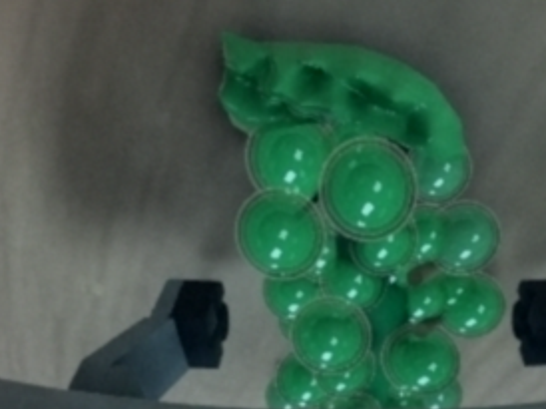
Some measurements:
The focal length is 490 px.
Prompt: What distance is the point at <537, 134> from the camera at, in cm? Round it. Say it as you would aloud.
Response: Eleven centimetres

Prompt: How far from the point at <345, 248> is the point at <244, 388>, in cm? Round it. Say it as you would aloud.
Response: Nine centimetres

Prompt: does the point at <244, 388> sit closer to the lens than the point at <289, 18> does
Reply YES or NO.
Response: NO

Prompt: Depth reading at the point at <116, 0>, in cm? Round it. Say it as you would aloud.
Response: Eleven centimetres

Prompt: Distance from camera: which is greater, the point at <517, 356> or the point at <345, 248>?
Response: The point at <517, 356>

Prompt: Where along the depth axis is the point at <397, 306>, counting from the camera, in cm? Round it. Say it as you would aloud.
Response: Twelve centimetres

Prompt: If you measured straight from the point at <289, 18> to the point at <537, 134> with a ruler, what would you get, in cm? Round it. Say it as you would aloud.
Response: Seven centimetres

